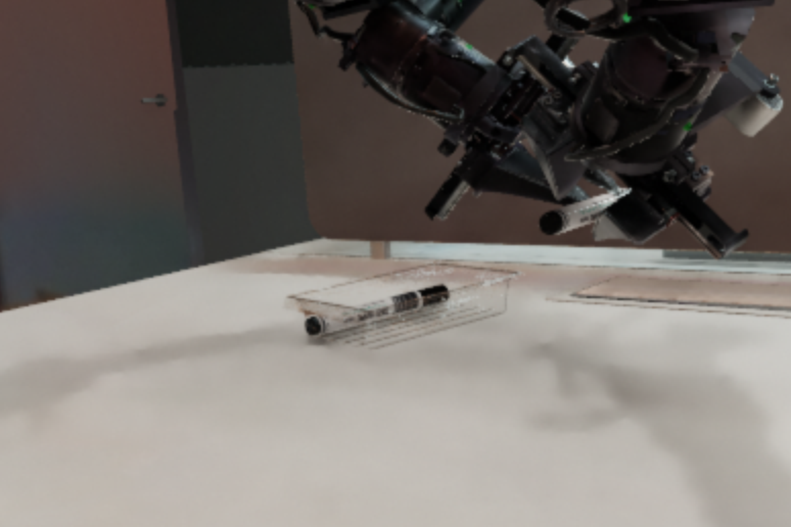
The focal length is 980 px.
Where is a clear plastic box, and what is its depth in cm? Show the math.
Pixel: (460, 299)
Edge pixels: (309, 326), (527, 276)
Size in the image = √((527 − 309)² + (326 − 276)²) = 224 px
Physical size ≈ 17.7 cm
Depth = focal length × physical size ÷ size in the image = 980 × 17.7 ÷ 224 = 77.4 cm
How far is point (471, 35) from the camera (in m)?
0.985
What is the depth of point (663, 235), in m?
0.887
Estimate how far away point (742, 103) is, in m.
0.570
